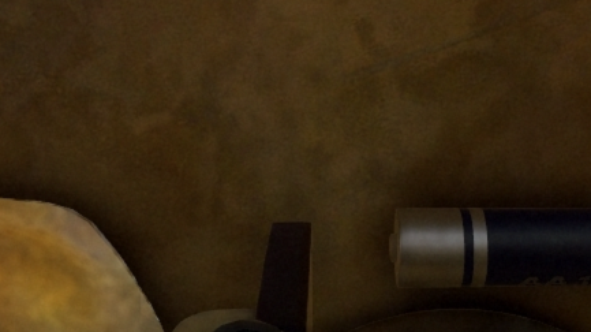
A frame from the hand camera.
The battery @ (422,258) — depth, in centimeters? around 16 centimeters
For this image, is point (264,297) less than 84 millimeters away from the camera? nope
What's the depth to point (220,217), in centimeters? around 18 centimeters
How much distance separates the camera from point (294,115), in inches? around 7 inches
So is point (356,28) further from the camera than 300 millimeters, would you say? nope
